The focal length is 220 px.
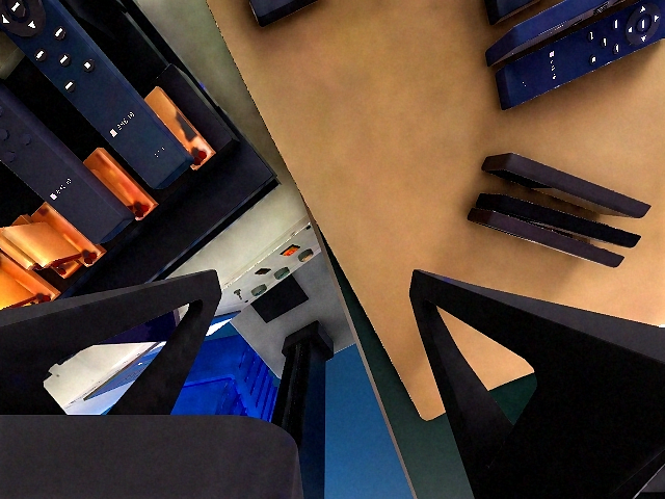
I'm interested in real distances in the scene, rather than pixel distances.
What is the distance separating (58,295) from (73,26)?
22.5cm

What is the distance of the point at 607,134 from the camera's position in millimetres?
221

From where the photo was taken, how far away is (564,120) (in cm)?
21.6

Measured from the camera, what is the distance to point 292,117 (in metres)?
0.198

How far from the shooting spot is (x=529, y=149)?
22.3cm

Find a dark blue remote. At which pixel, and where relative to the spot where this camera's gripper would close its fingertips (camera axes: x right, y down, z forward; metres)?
[120,103], offset (-0.127, -0.108, 0.038)

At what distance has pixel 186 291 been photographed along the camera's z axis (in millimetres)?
80

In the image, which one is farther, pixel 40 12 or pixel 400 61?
pixel 400 61

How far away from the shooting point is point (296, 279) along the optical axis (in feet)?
2.697

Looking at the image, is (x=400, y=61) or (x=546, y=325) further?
(x=400, y=61)

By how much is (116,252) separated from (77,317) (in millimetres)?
232

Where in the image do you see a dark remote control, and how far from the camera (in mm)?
[547, 241], 215 mm

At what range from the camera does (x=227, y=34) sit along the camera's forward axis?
0.578 ft

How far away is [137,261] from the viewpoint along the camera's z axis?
228 millimetres

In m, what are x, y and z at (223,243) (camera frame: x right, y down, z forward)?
(-0.148, -0.008, 0.303)

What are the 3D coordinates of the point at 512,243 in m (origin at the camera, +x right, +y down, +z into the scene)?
(0.203, -0.006, 0.251)

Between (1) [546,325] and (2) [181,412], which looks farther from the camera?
(2) [181,412]

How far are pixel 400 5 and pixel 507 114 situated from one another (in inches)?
5.40

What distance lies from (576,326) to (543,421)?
0.76 inches
